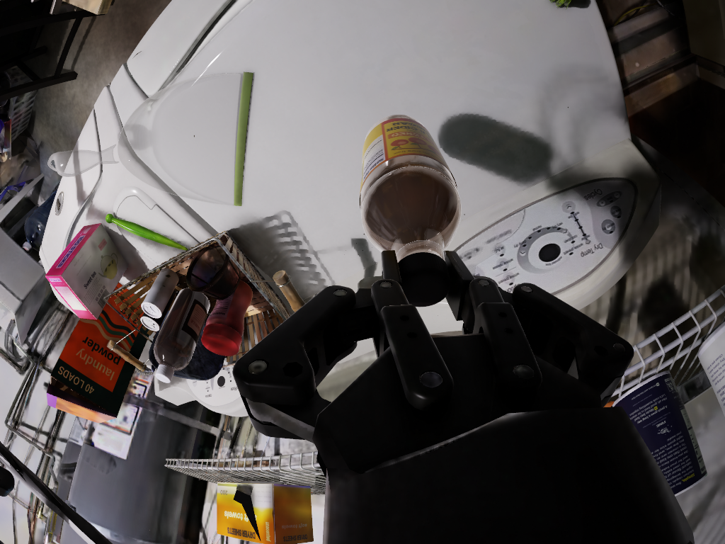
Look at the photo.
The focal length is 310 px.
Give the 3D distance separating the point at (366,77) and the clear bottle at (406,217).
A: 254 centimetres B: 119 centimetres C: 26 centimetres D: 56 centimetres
C

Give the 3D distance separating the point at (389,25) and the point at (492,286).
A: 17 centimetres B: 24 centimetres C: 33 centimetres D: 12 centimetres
C

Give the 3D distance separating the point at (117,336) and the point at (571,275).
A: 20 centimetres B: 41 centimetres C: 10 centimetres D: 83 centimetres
D

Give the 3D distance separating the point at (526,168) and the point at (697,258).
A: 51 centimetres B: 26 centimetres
A

